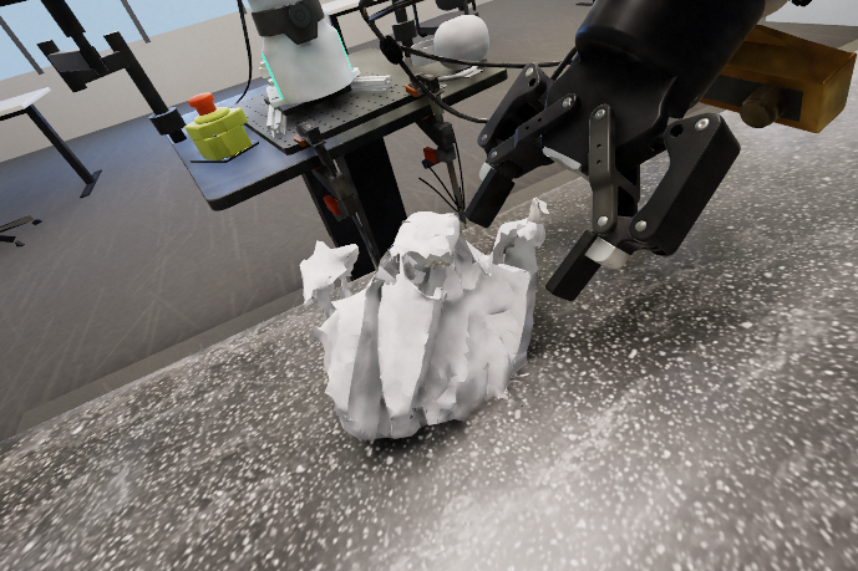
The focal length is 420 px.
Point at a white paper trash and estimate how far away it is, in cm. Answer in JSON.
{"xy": [384, 386], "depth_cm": 18.7}
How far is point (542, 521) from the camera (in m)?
0.177
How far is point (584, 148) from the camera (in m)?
0.221
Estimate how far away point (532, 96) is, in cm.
26.2
